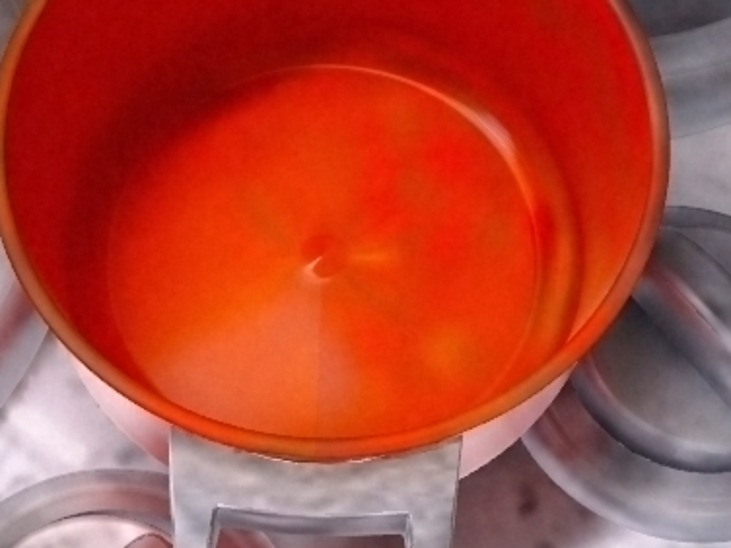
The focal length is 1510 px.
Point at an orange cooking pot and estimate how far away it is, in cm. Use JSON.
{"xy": [319, 171], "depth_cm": 22.9}
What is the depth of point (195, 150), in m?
0.231
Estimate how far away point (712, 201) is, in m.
0.239
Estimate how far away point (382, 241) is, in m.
0.225
